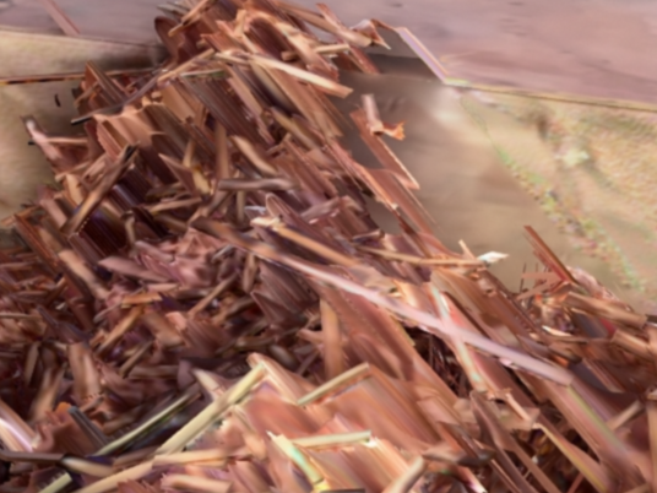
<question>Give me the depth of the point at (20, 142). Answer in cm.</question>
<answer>33.7 centimeters</answer>
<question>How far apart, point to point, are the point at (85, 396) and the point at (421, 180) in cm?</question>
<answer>13.5 centimeters</answer>
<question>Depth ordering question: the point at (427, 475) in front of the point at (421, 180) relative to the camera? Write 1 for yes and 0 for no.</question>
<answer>1</answer>
